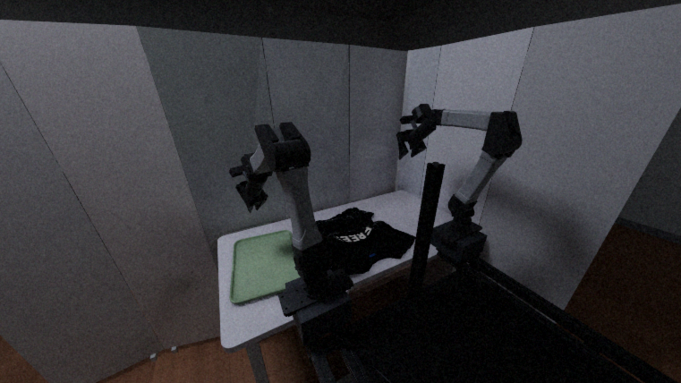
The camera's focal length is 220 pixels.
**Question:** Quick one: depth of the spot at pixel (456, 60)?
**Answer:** 1.063 m

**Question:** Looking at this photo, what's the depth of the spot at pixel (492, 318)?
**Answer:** 0.667 m

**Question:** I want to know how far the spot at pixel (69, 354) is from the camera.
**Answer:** 1.056 m

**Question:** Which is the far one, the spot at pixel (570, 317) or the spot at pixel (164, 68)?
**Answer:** The spot at pixel (164, 68)

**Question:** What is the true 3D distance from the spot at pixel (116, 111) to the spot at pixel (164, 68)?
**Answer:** 0.236 m

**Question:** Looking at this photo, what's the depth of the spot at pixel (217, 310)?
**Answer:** 1.290 m

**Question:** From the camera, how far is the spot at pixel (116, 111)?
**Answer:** 0.817 m

